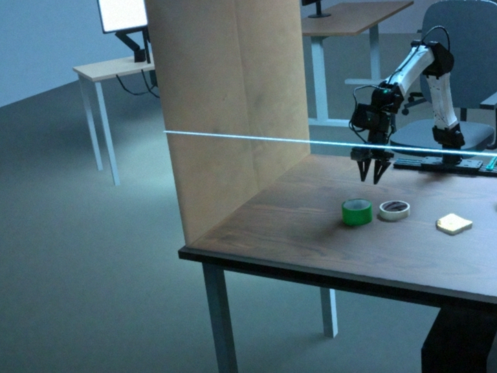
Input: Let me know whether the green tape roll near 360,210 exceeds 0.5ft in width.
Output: no
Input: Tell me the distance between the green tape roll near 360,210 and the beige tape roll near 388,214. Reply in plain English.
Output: Straight-line distance, the green tape roll near 360,210 to the beige tape roll near 388,214: 0.3ft.
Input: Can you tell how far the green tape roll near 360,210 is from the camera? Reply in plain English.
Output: From where the picture was taken, the green tape roll near 360,210 is about 6.8ft away.
